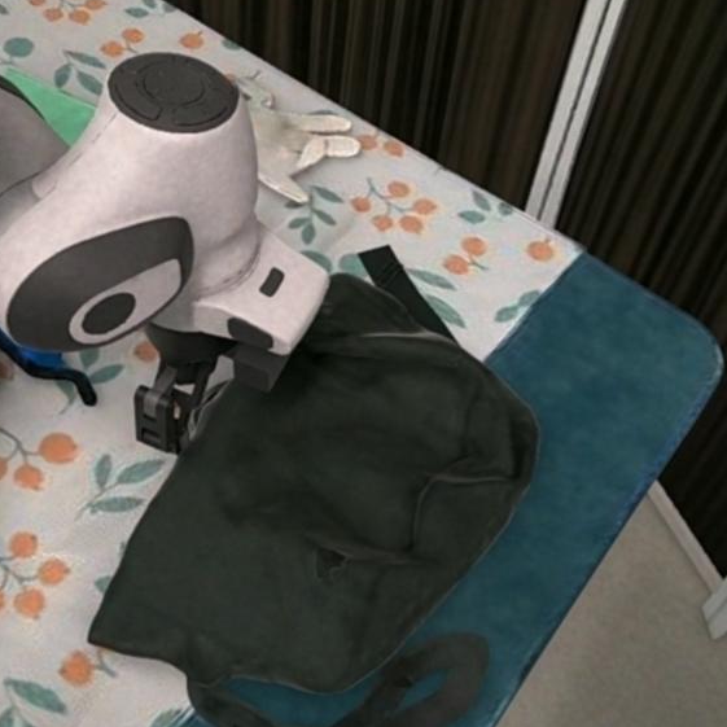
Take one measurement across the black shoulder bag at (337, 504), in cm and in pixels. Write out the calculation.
True size ≈ 23.2 cm
Endpoints: (194, 431), (468, 571)
Size in pixels = √((468 - 194)² + (571 - 431)²) = 308 px
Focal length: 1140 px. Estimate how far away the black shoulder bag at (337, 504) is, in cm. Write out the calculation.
Depth = focal length · true size / size in pixels = 1140 · 23.2 / 308 = 85.9 cm
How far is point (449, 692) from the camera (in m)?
0.83
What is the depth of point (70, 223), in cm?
58.8
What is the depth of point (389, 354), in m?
0.92
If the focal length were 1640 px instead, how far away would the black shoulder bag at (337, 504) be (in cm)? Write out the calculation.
Depth = focal length · true size / size in pixels = 1640 · 23.2 / 308 = 123.5 cm
